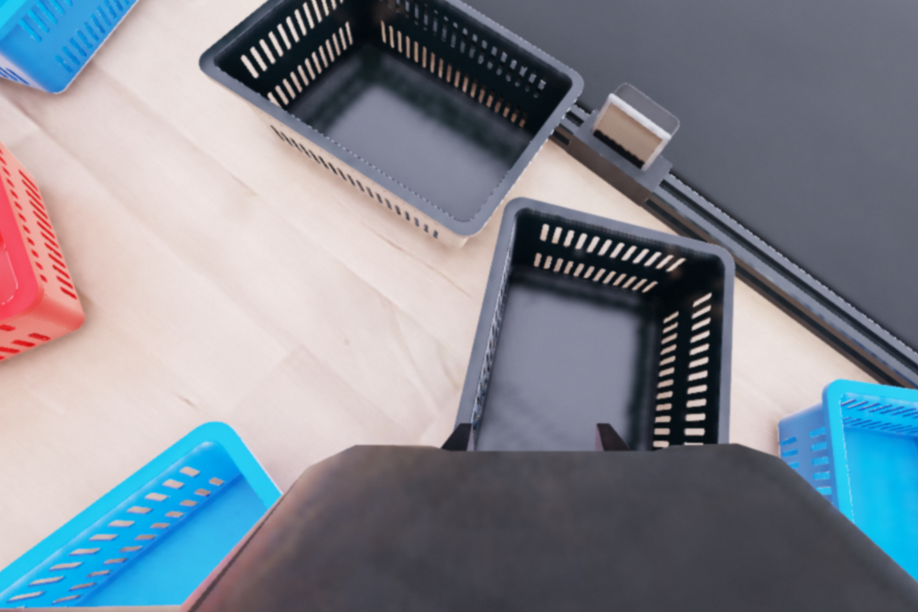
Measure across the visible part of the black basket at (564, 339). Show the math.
Real size ~ 11.5 cm
Edges: (479, 319), (731, 377)
Apparent size = sqrt((731 - 479)**2 + (377 - 319)**2) = 259 px
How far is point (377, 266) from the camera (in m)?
0.285
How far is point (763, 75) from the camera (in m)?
0.372
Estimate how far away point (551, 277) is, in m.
0.297
